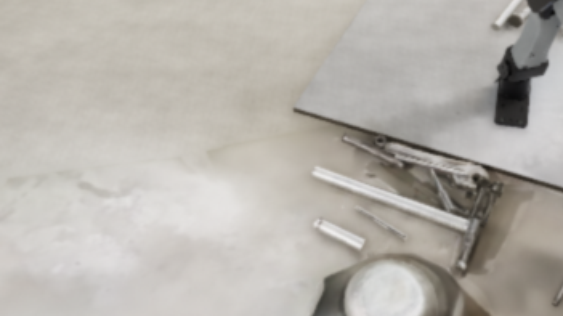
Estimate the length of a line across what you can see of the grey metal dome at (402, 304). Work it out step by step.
Physical size ≈ 16.5 cm
Edges: (344, 304), (437, 304)
Apparent size = 437 - 344 = 93 px
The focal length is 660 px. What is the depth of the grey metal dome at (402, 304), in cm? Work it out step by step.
Distance = focal length × physical size / apparent size = 660 × 16.5 / 93 = 117.1 cm
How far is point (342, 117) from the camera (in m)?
1.533
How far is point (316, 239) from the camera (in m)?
1.352
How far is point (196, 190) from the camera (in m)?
1.473
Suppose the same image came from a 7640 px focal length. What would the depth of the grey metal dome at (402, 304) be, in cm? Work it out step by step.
Distance = focal length × physical size / apparent size = 7640 × 16.5 / 93 = 1355.5 cm
